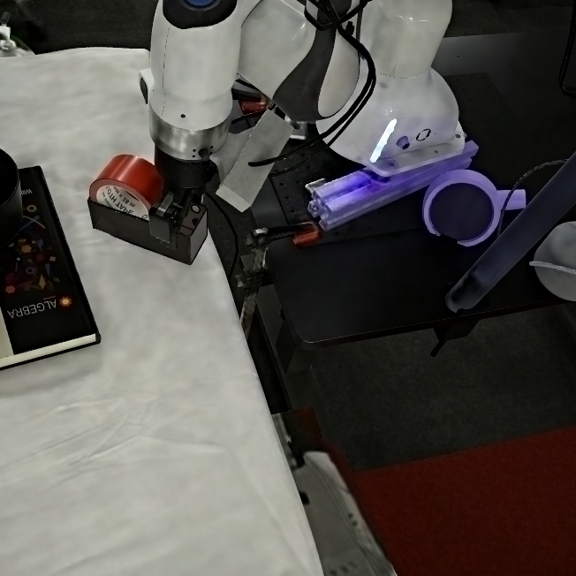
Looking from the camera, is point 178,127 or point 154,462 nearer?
point 178,127

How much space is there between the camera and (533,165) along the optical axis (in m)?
1.178

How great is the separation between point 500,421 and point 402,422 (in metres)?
0.251

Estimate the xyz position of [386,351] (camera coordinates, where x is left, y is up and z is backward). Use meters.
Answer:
(-0.248, -0.159, -1.830)

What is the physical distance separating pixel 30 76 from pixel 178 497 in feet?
2.310

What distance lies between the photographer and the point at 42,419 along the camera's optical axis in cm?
82.5

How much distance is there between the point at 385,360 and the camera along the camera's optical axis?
181.3 cm

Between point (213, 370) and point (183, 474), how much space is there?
139 mm

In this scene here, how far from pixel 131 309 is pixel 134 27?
168.7 centimetres

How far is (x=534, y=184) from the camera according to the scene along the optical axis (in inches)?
45.47

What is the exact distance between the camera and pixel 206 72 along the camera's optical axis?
0.695m

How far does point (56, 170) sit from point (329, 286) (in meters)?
0.422

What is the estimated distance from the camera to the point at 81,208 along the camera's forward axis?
1006 mm

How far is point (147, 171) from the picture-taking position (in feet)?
2.994

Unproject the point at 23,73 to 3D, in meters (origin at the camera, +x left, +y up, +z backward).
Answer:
(0.411, 0.333, -1.126)

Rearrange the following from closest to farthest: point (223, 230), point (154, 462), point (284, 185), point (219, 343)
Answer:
point (154, 462)
point (219, 343)
point (284, 185)
point (223, 230)

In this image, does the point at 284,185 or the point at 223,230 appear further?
the point at 223,230

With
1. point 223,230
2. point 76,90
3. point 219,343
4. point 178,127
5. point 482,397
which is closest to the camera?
point 178,127

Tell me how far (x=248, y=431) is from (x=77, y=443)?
7.82 inches

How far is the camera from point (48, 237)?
936 mm

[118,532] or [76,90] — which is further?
[76,90]

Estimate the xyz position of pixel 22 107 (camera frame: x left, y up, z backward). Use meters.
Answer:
(0.401, 0.272, -1.093)

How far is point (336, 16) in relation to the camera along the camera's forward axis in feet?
2.160
